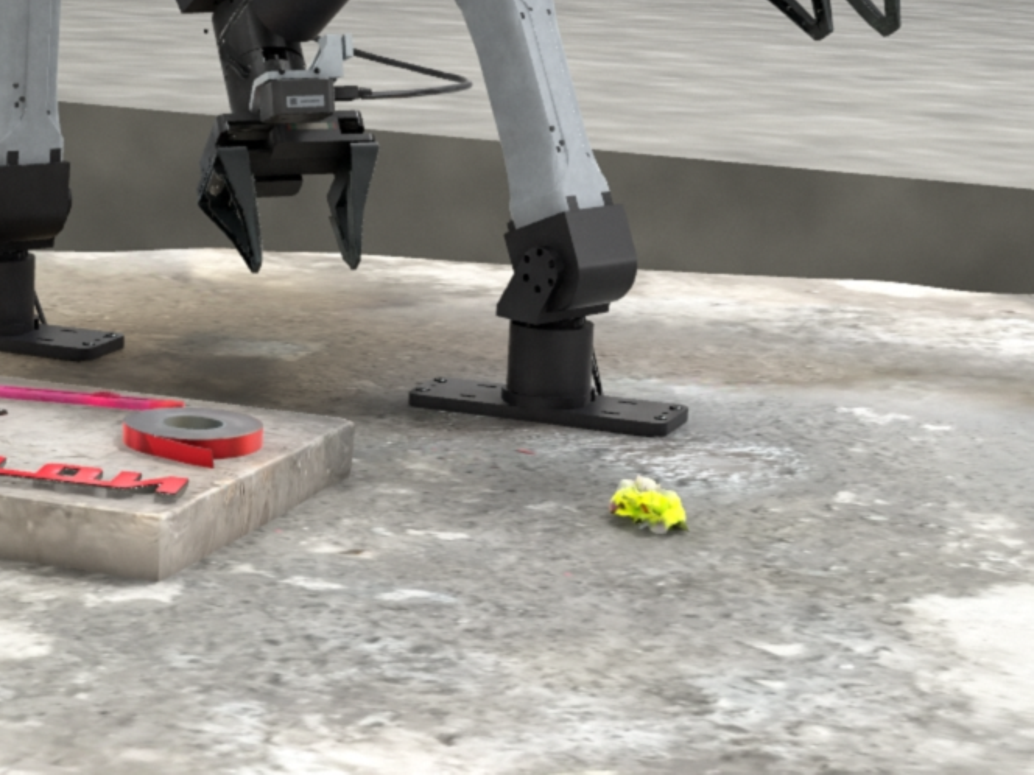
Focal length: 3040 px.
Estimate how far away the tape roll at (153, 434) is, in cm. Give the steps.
Actual span ~ 8.9 cm
Edges: (123, 438), (263, 438)
Apparent span = 263 - 123 = 140 px
Distance = focal length * actual span / apparent span = 3040 * 8.9 / 140 = 193.3 cm
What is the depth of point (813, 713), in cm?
160.1
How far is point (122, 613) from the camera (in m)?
1.715
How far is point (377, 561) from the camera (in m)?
1.844
